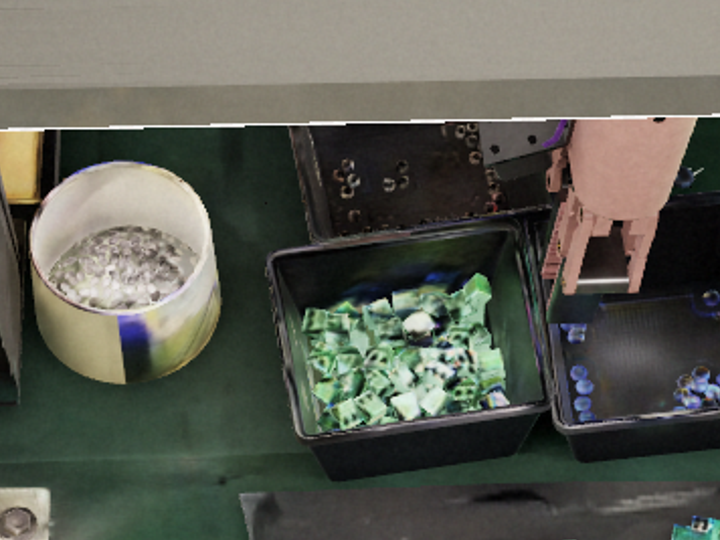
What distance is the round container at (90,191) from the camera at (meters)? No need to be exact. approx. 2.0 meters
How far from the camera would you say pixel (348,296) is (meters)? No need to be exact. approx. 2.0 meters
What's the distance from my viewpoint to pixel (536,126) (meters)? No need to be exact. approx. 1.8 meters
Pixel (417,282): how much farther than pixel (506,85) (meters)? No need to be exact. approx. 0.8 meters
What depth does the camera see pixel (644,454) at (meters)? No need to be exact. approx. 1.9 meters
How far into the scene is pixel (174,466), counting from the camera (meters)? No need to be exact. approx. 1.9 meters
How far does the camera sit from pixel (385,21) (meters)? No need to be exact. approx. 1.2 meters
